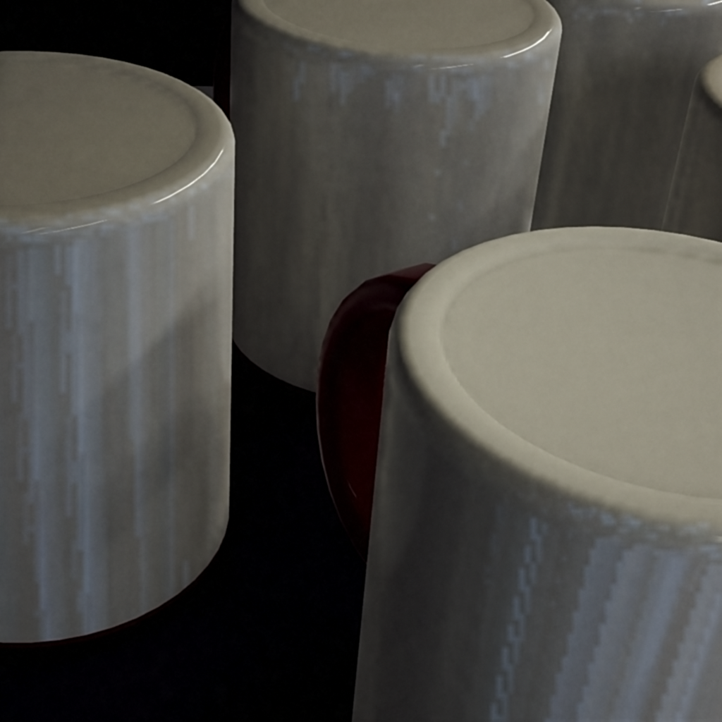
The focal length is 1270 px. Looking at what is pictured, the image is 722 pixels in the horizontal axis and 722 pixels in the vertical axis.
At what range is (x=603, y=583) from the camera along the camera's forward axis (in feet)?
0.512

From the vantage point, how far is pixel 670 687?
0.534ft

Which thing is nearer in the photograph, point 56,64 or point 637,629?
point 637,629

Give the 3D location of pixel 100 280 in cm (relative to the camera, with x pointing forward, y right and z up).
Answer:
(21.3, -4.4, 1.4)

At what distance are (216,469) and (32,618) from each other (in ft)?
0.154

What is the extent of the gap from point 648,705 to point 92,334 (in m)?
0.110

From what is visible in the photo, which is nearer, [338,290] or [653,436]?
[653,436]

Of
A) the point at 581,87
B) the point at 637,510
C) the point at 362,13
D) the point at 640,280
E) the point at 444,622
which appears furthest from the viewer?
the point at 581,87

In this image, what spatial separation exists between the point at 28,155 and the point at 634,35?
0.175 m

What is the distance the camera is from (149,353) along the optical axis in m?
0.227

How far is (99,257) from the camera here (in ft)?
0.689

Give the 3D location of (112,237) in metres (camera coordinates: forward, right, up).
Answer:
(0.210, -0.041, 0.020)

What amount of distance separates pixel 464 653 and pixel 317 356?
0.516 ft

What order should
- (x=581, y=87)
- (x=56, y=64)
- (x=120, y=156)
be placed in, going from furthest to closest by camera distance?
(x=581, y=87)
(x=56, y=64)
(x=120, y=156)

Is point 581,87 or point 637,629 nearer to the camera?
point 637,629

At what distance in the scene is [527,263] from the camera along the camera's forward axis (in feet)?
0.670

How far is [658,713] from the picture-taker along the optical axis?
16.5cm

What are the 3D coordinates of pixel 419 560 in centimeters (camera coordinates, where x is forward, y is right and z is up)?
(17.7, 0.8, -2.8)

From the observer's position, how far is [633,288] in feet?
0.655

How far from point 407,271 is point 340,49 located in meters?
0.078

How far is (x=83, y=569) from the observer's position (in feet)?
0.801

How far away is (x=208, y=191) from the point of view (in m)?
0.224

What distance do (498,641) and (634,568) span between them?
25 mm
